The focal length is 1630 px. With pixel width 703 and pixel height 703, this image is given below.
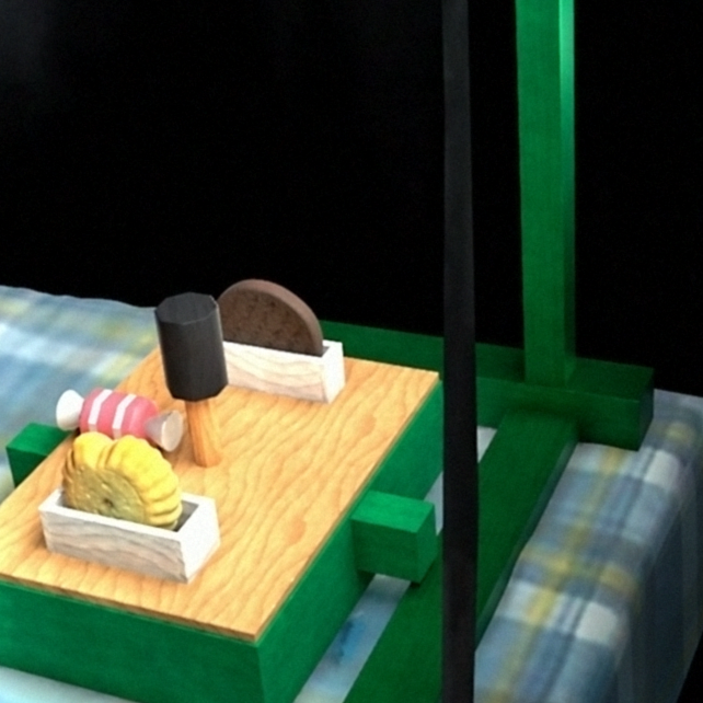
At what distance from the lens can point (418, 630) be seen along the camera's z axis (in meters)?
0.54

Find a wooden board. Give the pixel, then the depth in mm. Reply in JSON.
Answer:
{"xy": [252, 430], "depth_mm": 588}

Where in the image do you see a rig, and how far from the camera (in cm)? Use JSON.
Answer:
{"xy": [615, 412], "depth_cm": 62.5}

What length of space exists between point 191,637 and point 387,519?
0.08 m

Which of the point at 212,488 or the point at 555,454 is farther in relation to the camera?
the point at 555,454

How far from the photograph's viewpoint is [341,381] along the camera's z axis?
0.61 meters

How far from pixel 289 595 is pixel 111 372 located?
227mm

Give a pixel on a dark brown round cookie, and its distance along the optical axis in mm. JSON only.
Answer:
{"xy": [243, 322], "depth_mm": 599}

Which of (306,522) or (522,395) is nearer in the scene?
(306,522)

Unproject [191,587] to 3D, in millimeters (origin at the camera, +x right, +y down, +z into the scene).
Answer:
(-51, 75, 515)

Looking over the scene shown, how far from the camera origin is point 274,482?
1.837 feet

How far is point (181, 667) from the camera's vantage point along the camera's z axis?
0.52m

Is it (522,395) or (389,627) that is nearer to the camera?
(389,627)

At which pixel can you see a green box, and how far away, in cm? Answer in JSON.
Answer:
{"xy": [114, 652], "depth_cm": 52.5}

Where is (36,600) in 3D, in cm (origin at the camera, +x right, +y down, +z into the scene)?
(-10.2, 8.1, 52.8)

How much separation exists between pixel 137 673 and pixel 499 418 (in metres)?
0.19

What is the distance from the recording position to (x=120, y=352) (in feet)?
2.39

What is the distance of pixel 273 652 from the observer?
1.663 feet

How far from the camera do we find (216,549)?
531mm

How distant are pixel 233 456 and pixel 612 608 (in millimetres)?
142

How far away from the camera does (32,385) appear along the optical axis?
709 mm

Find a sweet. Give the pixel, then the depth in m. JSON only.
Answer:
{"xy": [118, 408], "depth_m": 0.573}
